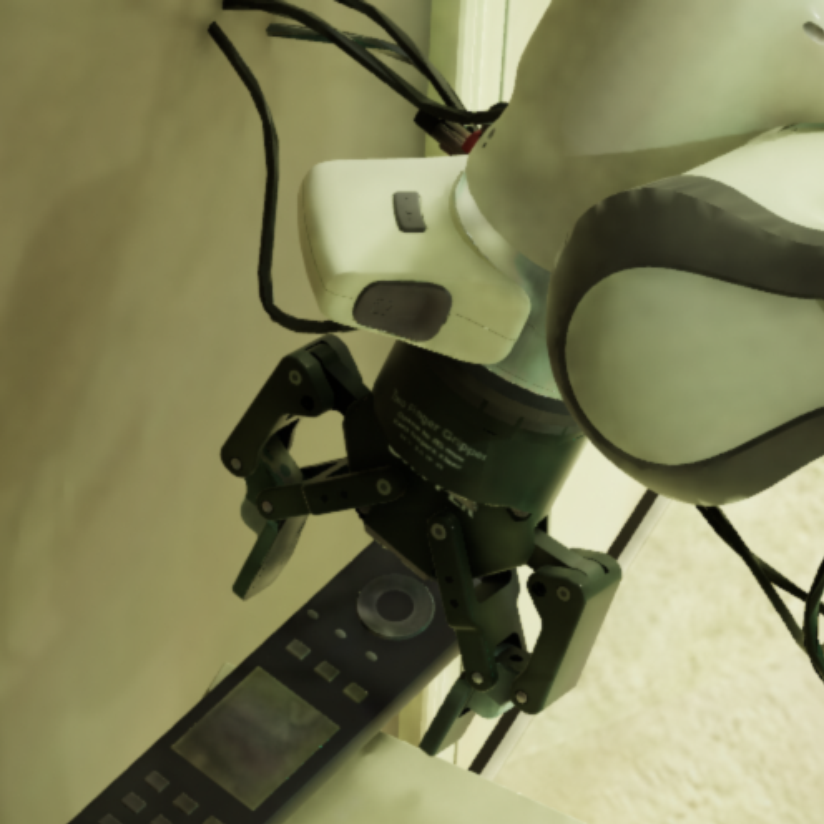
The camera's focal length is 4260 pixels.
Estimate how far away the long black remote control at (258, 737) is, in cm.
159.8
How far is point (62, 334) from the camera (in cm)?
151.9
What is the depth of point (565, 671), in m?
1.494
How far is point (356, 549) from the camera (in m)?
1.991
